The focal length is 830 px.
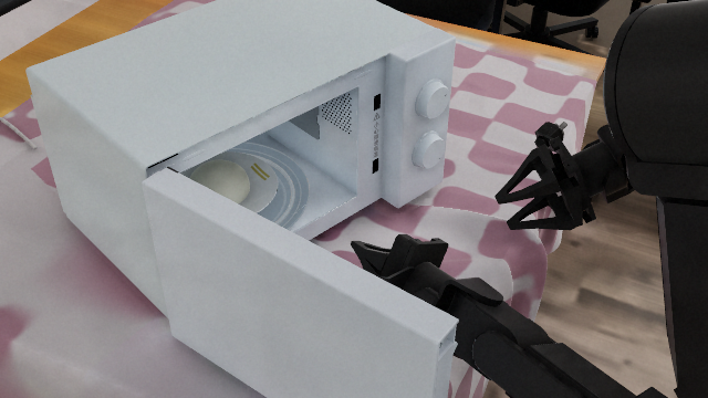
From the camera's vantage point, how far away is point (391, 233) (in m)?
1.160

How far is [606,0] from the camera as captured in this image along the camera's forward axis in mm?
2650

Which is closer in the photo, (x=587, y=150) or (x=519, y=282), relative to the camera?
(x=587, y=150)

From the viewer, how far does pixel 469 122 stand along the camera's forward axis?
1.373m

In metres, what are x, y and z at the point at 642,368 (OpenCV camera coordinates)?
(0.673, 0.397, 1.939)

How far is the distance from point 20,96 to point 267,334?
2.712 ft

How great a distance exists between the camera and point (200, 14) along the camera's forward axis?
112.1cm

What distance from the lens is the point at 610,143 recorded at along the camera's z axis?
99.7 centimetres

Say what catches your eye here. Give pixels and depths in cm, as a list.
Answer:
- white microwave (305, 56): 103.2 cm

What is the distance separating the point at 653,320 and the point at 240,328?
147.0cm

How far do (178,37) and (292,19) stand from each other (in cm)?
15.3

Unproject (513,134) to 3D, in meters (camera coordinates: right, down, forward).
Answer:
(0.260, -0.105, 1.348)

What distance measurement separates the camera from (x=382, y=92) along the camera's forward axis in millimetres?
1078

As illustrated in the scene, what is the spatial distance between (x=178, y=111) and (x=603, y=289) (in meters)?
1.504

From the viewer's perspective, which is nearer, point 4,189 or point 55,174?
point 55,174

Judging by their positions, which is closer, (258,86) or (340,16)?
(258,86)

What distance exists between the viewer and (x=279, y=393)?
89.9 cm

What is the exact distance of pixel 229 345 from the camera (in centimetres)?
91.3
